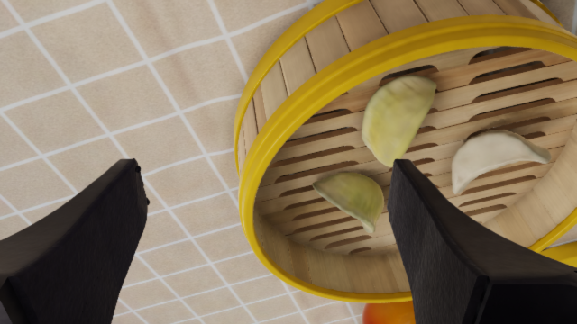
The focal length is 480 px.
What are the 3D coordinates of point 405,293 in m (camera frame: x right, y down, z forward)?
(0.084, 0.095, 0.345)

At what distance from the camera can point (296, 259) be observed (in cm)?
33.2

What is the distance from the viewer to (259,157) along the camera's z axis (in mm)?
234

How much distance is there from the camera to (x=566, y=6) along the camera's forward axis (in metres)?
0.27

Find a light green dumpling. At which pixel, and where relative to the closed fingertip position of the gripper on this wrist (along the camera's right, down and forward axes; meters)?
(398, 115), offset (0.065, -0.031, 0.089)

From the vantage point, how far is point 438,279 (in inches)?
4.42

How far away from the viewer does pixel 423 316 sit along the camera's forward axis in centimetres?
12.6

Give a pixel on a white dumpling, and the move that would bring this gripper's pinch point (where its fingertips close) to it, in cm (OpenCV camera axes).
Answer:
[503,148], offset (13.1, -1.5, 11.4)

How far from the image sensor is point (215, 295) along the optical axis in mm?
440

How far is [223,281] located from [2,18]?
0.27 metres

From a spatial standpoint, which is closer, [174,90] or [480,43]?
[480,43]

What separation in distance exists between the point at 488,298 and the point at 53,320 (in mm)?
89

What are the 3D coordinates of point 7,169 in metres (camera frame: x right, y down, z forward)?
(-0.180, 0.005, 0.307)

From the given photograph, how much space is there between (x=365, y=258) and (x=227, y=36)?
0.665 ft

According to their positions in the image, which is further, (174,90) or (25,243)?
(174,90)

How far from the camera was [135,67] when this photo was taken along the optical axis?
10.46 inches

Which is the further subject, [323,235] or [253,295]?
[253,295]

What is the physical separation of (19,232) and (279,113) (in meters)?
0.13

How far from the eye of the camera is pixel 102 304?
128 mm
